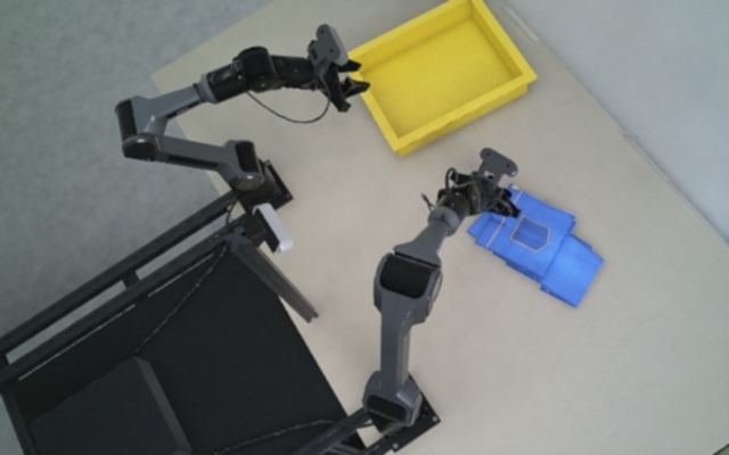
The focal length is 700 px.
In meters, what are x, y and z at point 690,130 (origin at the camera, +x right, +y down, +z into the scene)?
(0.632, -0.189, 1.351)

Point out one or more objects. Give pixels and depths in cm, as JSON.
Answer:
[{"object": "blue trousers", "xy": [551, 261], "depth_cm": 145.4}, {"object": "tub", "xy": [442, 85], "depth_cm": 167.2}]

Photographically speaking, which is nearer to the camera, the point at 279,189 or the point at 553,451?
the point at 553,451

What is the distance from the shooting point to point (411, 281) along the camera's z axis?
1.078m

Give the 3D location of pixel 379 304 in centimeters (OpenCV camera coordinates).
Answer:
(2.4, 12.2, 111.1)

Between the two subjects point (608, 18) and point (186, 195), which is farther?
point (186, 195)

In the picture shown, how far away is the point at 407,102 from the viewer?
1.671m

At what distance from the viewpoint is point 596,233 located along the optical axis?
1.490 metres

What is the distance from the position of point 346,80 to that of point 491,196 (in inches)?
13.77

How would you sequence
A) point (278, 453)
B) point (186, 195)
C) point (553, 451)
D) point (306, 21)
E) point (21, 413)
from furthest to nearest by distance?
point (186, 195), point (306, 21), point (21, 413), point (278, 453), point (553, 451)

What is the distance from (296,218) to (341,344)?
1.032 ft

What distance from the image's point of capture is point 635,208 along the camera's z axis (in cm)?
149.5

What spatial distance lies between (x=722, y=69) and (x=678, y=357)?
0.563 metres

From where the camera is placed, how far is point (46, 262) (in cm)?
254.4

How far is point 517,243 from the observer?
4.851 feet

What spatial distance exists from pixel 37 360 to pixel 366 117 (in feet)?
3.084

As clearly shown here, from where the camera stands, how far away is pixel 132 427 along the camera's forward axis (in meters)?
1.438

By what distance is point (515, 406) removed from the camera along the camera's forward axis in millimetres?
1392
